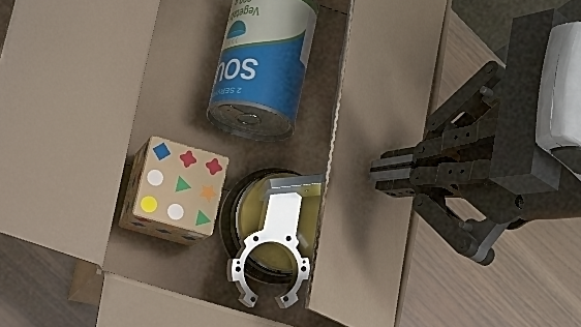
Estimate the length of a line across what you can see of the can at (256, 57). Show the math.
Actual size: about 6.4 cm
Endpoints: (221, 49), (305, 68)
Apparent size = sqrt((305 - 221)^2 + (68 - 49)^2) = 86 px
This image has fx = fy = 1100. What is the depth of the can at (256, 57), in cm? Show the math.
Distance from the camera = focal length * actual size / apparent size = 1100 * 6.4 / 86 = 81.9 cm
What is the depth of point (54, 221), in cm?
66.8
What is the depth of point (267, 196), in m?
0.786
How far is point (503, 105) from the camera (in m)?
0.569
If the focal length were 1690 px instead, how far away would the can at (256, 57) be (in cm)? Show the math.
Distance from the camera = focal length * actual size / apparent size = 1690 * 6.4 / 86 = 125.8 cm
